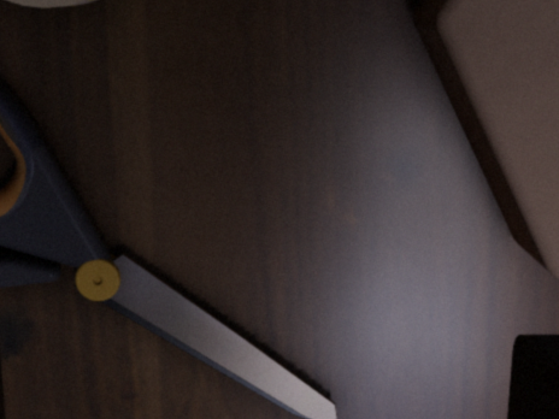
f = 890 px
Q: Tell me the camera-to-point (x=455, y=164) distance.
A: 11.8 inches
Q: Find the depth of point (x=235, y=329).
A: 12.3 inches
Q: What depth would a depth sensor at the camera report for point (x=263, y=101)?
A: 11.5 inches
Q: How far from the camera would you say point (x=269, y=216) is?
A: 11.9 inches
